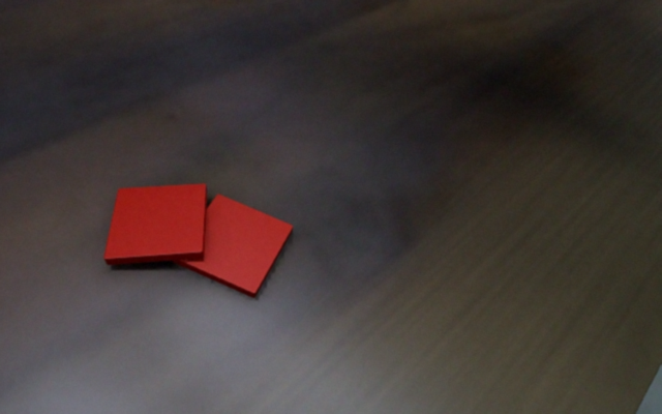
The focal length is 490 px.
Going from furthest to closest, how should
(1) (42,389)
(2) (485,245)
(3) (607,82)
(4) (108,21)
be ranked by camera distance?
1. (3) (607,82)
2. (4) (108,21)
3. (2) (485,245)
4. (1) (42,389)

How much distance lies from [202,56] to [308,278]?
10.7 cm

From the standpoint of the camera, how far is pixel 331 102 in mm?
193

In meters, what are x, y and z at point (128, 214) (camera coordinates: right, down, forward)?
(-0.058, 0.002, 0.140)

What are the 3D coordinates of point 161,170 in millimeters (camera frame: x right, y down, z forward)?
(-54, -12, 158)

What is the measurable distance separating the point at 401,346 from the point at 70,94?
0.140 m

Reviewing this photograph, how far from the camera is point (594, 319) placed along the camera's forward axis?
0.497ft

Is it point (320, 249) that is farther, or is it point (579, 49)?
point (579, 49)

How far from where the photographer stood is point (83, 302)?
127 millimetres

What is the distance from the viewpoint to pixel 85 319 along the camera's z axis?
12.5 cm

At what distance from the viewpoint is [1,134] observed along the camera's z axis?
0.156 m

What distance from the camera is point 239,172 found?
0.536ft

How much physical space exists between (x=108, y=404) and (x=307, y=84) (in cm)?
13.3

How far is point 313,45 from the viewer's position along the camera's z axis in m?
0.215

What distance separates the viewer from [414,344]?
13.6cm

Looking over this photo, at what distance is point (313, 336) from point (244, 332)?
1.8 cm

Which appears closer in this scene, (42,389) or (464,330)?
(42,389)
